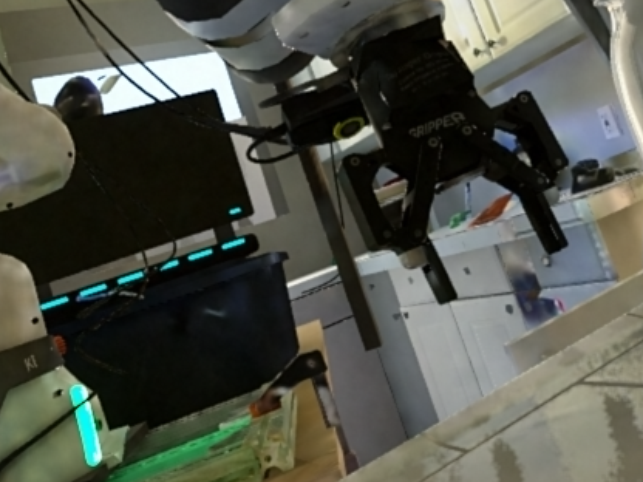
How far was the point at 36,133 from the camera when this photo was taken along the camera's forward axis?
66.3 cm

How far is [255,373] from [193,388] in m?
0.087

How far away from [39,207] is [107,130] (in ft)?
0.506

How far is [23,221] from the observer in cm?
98.2

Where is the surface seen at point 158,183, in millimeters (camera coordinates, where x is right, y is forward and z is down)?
(-260, 1034, -101)

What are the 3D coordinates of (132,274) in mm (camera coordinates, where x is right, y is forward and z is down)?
(-279, 979, 41)

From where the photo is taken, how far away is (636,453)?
0.712 ft

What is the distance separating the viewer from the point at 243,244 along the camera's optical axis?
3.353ft

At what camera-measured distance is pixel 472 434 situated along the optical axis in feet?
0.951

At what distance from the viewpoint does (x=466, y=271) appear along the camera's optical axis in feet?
6.205

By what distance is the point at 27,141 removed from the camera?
0.658m

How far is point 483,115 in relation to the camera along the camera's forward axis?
399 mm

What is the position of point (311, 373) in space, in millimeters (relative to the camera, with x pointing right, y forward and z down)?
(-7, 680, 130)

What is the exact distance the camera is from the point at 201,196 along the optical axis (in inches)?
41.32
